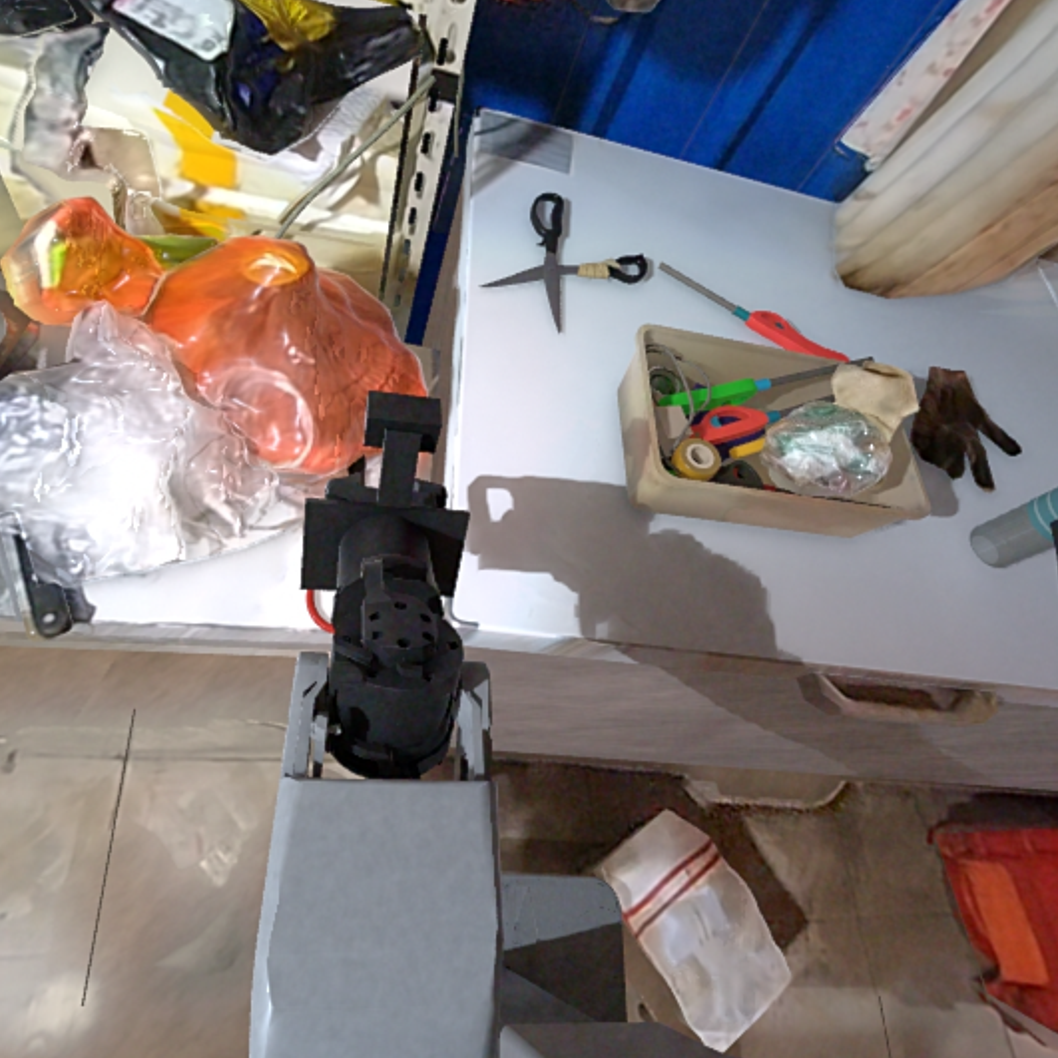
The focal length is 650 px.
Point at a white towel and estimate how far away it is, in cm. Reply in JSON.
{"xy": [716, 931], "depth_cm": 114.2}
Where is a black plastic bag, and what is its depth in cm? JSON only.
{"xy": [198, 32], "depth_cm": 57.4}
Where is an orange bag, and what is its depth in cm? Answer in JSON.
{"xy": [244, 349], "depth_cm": 59.1}
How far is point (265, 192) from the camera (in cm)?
66.9
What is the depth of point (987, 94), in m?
0.784
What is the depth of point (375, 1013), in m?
0.230
